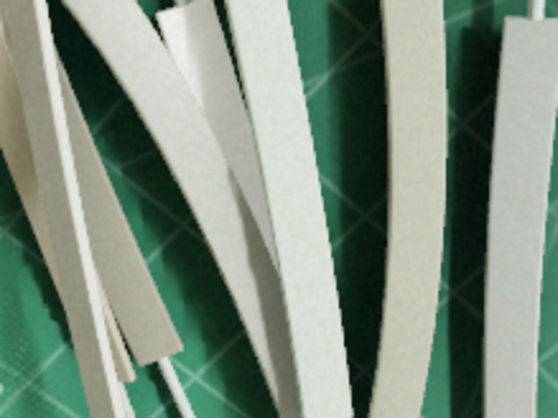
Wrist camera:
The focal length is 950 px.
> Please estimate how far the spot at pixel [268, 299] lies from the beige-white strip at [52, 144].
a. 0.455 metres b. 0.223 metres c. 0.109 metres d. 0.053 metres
d. 0.053 metres
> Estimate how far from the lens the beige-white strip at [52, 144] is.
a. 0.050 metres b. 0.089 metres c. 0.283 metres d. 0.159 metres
d. 0.159 metres
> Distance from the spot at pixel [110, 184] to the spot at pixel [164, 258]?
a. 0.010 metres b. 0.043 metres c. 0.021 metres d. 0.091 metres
c. 0.021 metres
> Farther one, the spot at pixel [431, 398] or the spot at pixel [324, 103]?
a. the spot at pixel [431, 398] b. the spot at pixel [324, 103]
a. the spot at pixel [431, 398]
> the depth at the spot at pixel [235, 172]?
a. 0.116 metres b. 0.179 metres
b. 0.179 metres
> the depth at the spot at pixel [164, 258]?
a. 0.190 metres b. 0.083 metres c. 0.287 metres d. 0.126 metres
a. 0.190 metres
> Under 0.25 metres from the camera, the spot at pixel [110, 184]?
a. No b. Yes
b. Yes
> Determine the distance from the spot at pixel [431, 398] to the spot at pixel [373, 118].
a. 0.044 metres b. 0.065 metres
b. 0.065 metres
